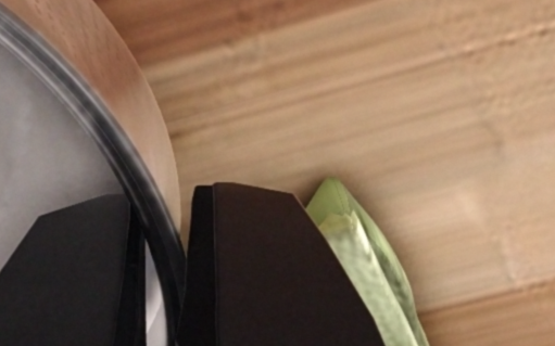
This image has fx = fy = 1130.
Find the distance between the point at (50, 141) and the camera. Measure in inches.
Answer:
5.4
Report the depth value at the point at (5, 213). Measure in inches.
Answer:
5.7
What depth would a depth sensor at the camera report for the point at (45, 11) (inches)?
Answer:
4.4
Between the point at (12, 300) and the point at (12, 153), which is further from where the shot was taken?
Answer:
point at (12, 153)
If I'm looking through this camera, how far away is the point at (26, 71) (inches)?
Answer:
5.2
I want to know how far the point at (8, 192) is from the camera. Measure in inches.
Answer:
5.6
